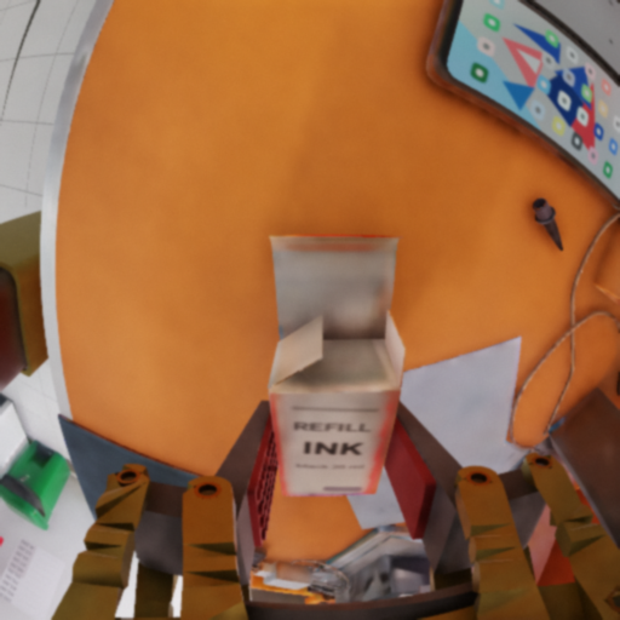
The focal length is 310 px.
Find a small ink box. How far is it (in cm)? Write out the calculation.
Pixel: (325, 424)
Opposite edges: (272, 365), (404, 365)
Span in the image = 404 − 272 = 132 px
Physical span ≈ 4.1 cm
Distance = focal length × physical span ÷ span in the image = 310 × 4.1 ÷ 132 = 9.6 cm
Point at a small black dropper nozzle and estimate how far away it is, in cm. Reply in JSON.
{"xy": [543, 214], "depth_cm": 13.0}
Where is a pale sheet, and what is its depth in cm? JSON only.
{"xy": [510, 458], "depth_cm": 22.9}
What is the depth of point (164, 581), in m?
0.051
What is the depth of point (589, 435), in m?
0.176
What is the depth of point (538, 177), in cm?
13.2
